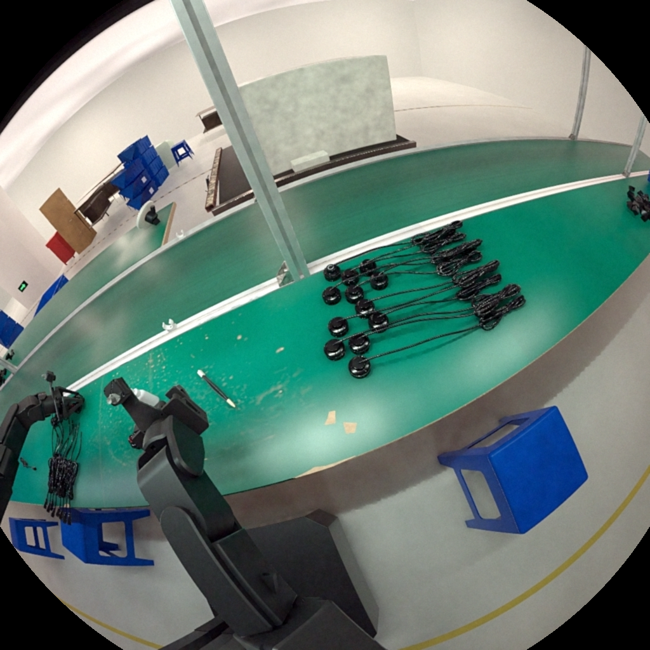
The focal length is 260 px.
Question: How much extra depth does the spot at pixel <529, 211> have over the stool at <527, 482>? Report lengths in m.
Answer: about 0.111 metres

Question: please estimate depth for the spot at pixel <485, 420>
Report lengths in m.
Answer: about 0.960 metres

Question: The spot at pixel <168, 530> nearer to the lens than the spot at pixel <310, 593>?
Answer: yep

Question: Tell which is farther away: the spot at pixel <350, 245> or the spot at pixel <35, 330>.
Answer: the spot at pixel <35, 330>

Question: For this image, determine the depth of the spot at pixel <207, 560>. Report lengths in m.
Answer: about 0.147 metres

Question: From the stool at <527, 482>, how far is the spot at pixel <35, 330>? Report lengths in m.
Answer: about 2.511 metres

